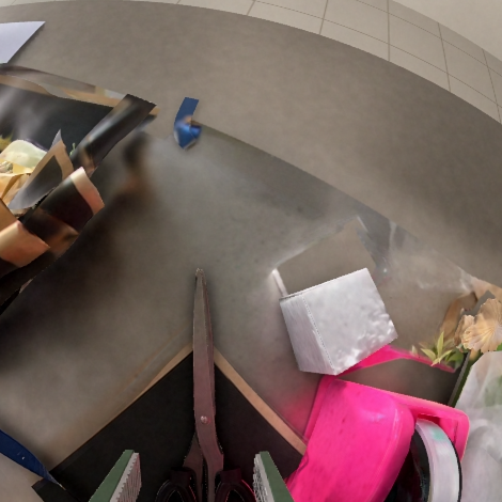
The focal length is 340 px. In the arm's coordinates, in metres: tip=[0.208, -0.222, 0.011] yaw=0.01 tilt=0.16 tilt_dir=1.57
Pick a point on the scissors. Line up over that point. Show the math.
Scissors: at (203, 437)
Going straight down, the gripper lands at: (198, 447)
Error right in the picture ≈ 0.003 m
Error up in the picture ≈ 0.008 m
Picture right, in the arm's axes = (cos(yaw), sin(yaw)) = (cos(0.01), sin(0.01)) = (1.000, 0.010)
Picture up, in the arm's axes = (-sin(yaw), cos(yaw)) = (-0.010, 1.000)
Move = error right * picture right + error up * picture up = 0.003 * (1.000, 0.010) + 0.008 * (-0.010, 1.000) = (0.003, 0.008) m
Goal = tip + move = (0.208, -0.222) + (0.003, 0.008) = (0.211, -0.214) m
Length of the move = sqrt(0.003^2 + 0.008^2) = 0.009 m
Lined up before moving (within 0.02 m)? 0.009 < 0.02, so yes
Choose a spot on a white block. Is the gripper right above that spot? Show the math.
White block: at (331, 332)
Going straight down, the gripper lands at: (198, 447)
Error right in the picture ≈ 0.075 m
Error up in the picture ≈ 0.075 m
Picture right, in the arm's axes = (cos(yaw), sin(yaw)) = (cos(0.01), sin(0.01)) = (1.000, 0.010)
Picture up, in the arm's axes = (-sin(yaw), cos(yaw)) = (-0.010, 1.000)
Move = error right * picture right + error up * picture up = 0.075 * (1.000, 0.010) + 0.075 * (-0.010, 1.000) = (0.074, 0.076) m
Goal = tip + move = (0.208, -0.222) + (0.074, 0.076) = (0.282, -0.146) m
Length of the move = sqrt(0.074^2 + 0.076^2) = 0.106 m
Lined up (within 0.02 m)? 0.106 >= 0.02, so no
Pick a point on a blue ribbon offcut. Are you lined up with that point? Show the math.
Blue ribbon offcut: at (187, 109)
Going straight down, the gripper lands at: (198, 447)
Error right in the picture ≈ -0.011 m
Error up in the picture ≈ 0.262 m
Picture right, in the arm's axes = (cos(yaw), sin(yaw)) = (cos(0.01), sin(0.01)) = (1.000, 0.010)
Picture up, in the arm's axes = (-sin(yaw), cos(yaw)) = (-0.010, 1.000)
Move = error right * picture right + error up * picture up = -0.011 * (1.000, 0.010) + 0.262 * (-0.010, 1.000) = (-0.014, 0.262) m
Goal = tip + move = (0.208, -0.222) + (-0.014, 0.262) = (0.194, 0.040) m
Length of the move = sqrt((-0.014)^2 + 0.262^2) = 0.262 m
Lined up (within 0.02 m)? 0.262 >= 0.02, so no
